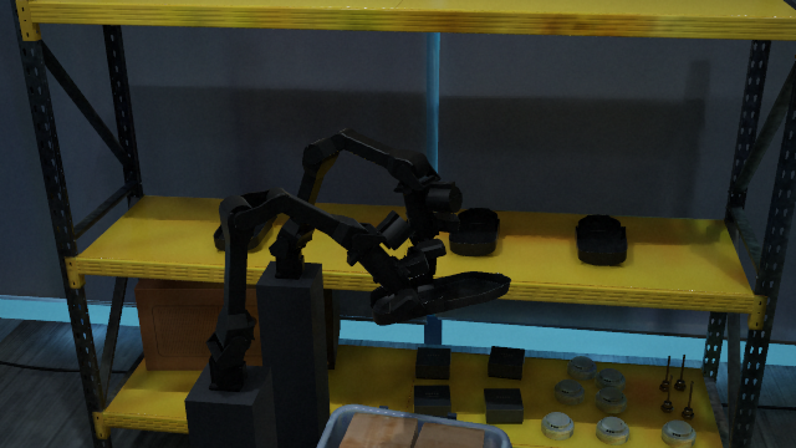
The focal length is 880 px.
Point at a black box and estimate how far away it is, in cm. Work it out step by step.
Location: (504, 366)
Edge pixels: (488, 360), (523, 364)
Size in pixels = sqrt((523 - 488)^2 + (364 - 360)^2) = 35 px
Physical size ≈ 11.3 cm
Depth = focal length * physical size / size in pixels = 880 * 11.3 / 35 = 284.1 cm
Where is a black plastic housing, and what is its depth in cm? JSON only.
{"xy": [453, 293], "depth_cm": 201.4}
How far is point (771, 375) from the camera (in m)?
3.284
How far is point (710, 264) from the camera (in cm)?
243.6
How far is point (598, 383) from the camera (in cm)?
282.0
